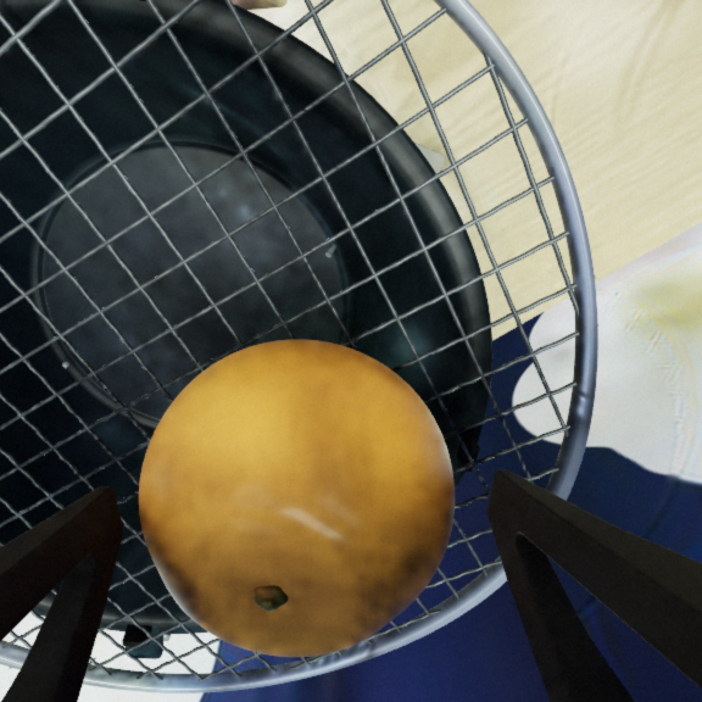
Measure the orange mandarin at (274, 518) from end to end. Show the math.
True size ≈ 6.6 cm
Endpoints: (182, 610), (408, 385)
Size in the image = √((408 - 182)² + (610 - 385)²) = 319 px
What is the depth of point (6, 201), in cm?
11.6
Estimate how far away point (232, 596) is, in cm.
9.3
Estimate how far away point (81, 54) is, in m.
0.129
